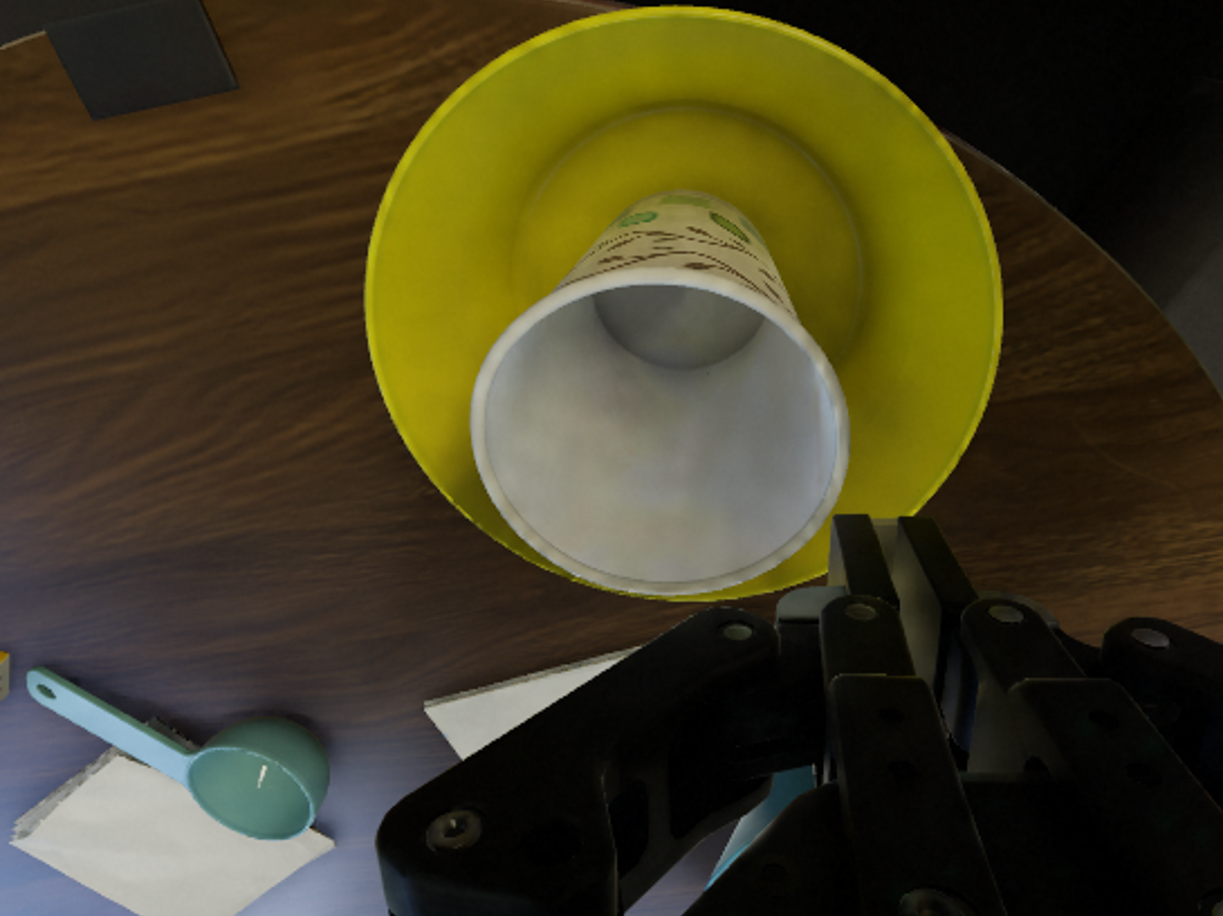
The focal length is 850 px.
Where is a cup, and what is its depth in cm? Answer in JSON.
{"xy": [645, 461], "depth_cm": 25.4}
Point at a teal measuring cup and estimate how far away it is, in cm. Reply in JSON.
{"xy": [277, 800], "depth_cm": 41.9}
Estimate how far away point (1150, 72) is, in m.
1.211
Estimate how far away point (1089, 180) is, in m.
1.288
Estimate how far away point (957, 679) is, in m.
0.128
